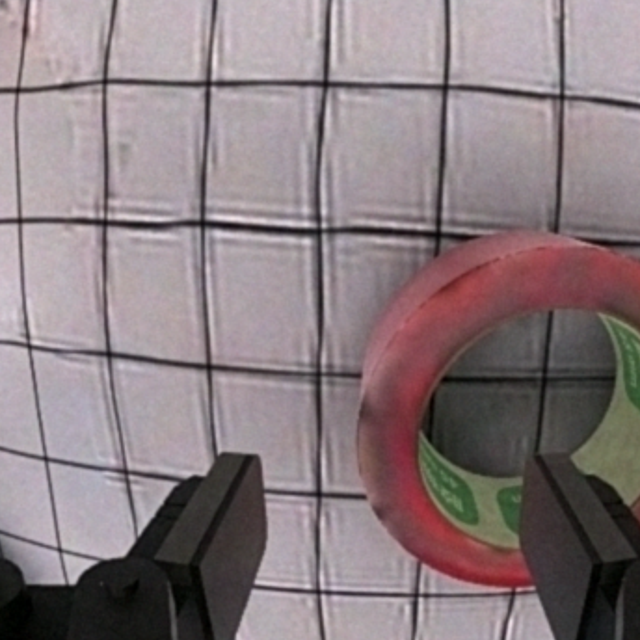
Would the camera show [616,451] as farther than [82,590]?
Yes

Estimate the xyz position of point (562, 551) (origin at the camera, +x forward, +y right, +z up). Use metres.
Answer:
(0.076, 0.035, -0.036)

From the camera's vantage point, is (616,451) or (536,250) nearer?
(536,250)

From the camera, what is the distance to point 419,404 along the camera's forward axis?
14.6 centimetres

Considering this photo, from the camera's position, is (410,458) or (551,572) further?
(410,458)

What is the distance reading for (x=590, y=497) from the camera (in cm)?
7.9

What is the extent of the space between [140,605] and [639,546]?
0.223 feet

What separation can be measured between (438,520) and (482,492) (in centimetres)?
3.9

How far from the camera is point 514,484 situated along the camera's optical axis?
0.632ft

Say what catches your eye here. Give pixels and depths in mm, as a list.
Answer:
- red tape roll (423,492): 153 mm

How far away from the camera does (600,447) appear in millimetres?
182

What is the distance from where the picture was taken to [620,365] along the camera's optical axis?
179 mm

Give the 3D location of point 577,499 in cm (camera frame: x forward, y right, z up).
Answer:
(7.9, 3.9, -2.9)

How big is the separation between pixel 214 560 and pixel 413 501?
0.089m

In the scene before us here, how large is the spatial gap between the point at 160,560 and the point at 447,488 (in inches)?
4.86

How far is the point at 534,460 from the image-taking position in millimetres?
94

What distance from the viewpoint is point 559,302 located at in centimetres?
13.6

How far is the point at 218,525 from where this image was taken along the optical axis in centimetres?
7.9
